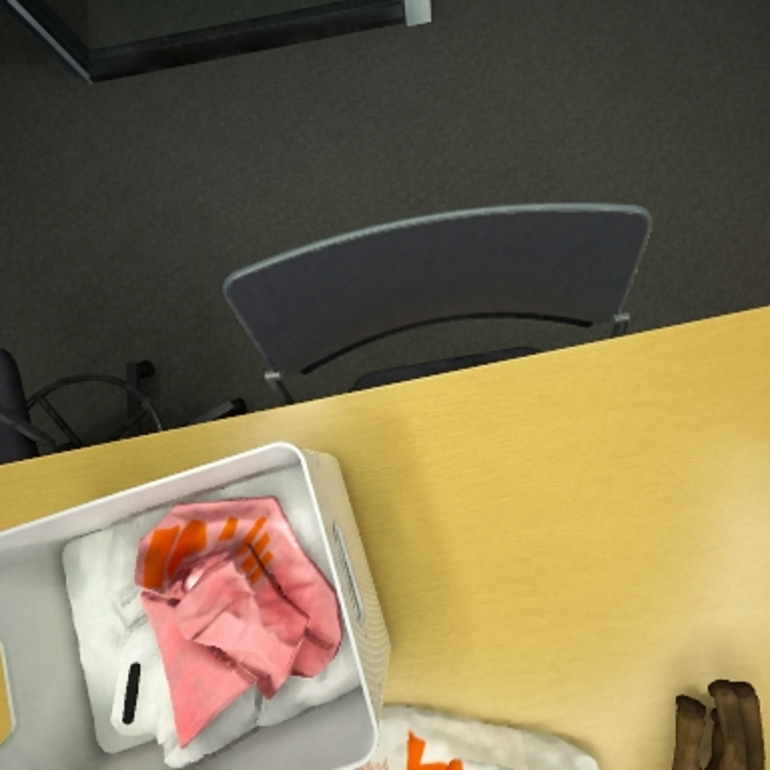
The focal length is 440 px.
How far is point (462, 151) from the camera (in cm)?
172.6
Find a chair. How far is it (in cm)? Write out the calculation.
Pixel: (536, 261)
Opposite edges: (247, 332), (645, 250)
Apparent size = √((645 - 247)² + (332 - 250)²) = 406 px
True size ≈ 48.3 cm
Depth = focal length · true size / apparent size = 440 · 48.3 / 406 = 52.3 cm
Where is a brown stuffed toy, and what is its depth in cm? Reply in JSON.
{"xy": [736, 696], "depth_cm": 47.8}
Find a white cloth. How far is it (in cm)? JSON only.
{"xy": [105, 614], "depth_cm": 53.3}
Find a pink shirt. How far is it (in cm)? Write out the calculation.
Pixel: (253, 588)
Opposite edges: (212, 501), (265, 697)
Apparent size = √((265 - 212)² + (697 - 501)²) = 203 px
True size ≈ 20.9 cm
Depth = focal length · true size / apparent size = 440 · 20.9 / 203 = 45.3 cm
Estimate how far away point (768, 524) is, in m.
0.556
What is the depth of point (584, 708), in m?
0.532
